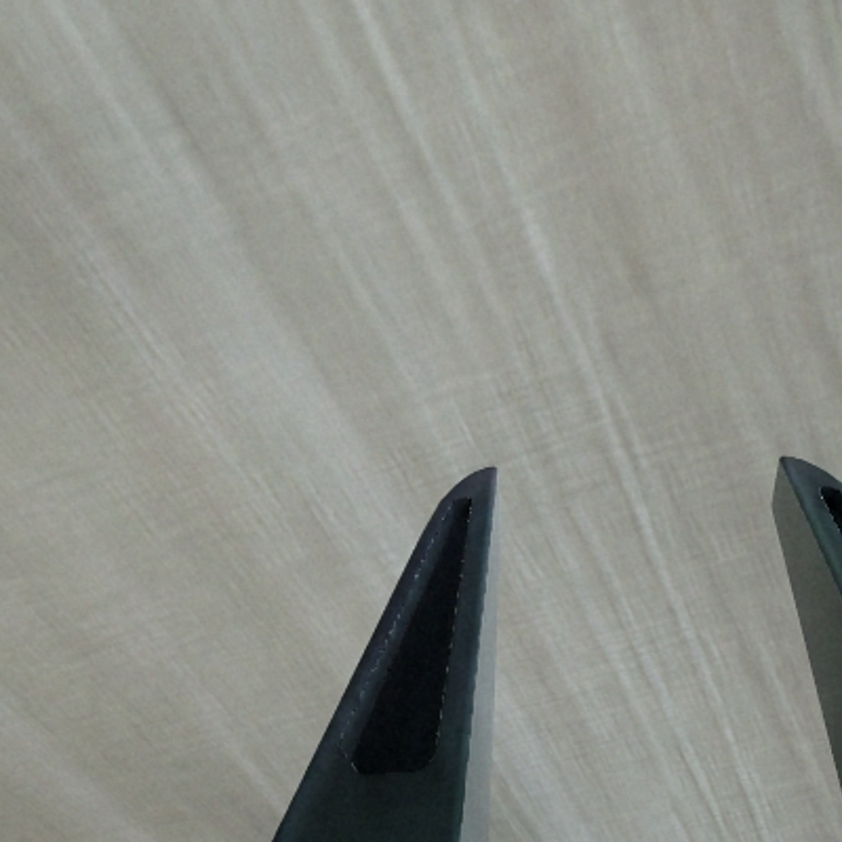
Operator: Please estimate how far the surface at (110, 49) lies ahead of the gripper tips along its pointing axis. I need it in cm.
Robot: 7.0 cm
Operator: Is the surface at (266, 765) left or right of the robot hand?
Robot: Left
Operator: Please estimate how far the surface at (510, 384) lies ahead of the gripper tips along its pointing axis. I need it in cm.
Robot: 6.9 cm
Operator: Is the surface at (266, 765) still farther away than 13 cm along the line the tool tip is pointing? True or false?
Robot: False
